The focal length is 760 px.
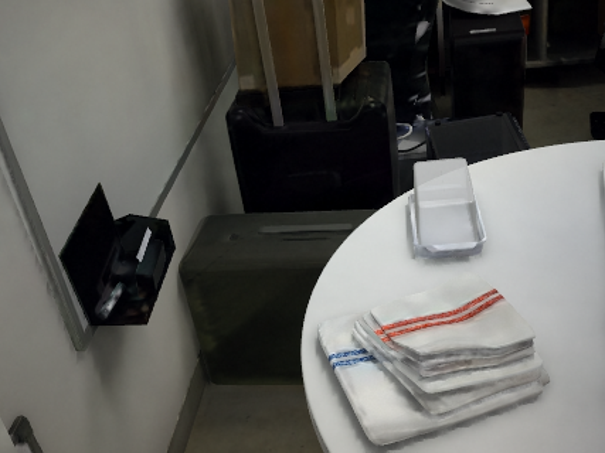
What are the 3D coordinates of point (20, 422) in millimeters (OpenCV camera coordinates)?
(-403, 281, 1078)

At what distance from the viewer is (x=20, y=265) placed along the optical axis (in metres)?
1.116

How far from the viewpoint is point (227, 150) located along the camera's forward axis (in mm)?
2267

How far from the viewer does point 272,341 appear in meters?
1.822

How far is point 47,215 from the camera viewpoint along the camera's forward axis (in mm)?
1176

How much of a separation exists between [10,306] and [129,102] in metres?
0.574

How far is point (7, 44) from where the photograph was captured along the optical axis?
1.090 metres

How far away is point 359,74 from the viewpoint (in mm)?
1926

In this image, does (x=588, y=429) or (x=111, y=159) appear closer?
(x=588, y=429)

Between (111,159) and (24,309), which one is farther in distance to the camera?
(111,159)

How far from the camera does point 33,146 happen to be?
45.09 inches

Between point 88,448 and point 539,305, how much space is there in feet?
2.627

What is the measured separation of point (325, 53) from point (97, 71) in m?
0.566

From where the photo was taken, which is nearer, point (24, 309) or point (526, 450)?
point (526, 450)

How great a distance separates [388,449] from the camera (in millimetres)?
777

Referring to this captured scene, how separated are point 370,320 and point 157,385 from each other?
858 millimetres

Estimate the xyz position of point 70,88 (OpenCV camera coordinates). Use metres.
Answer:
(-0.392, -0.233, 1.273)
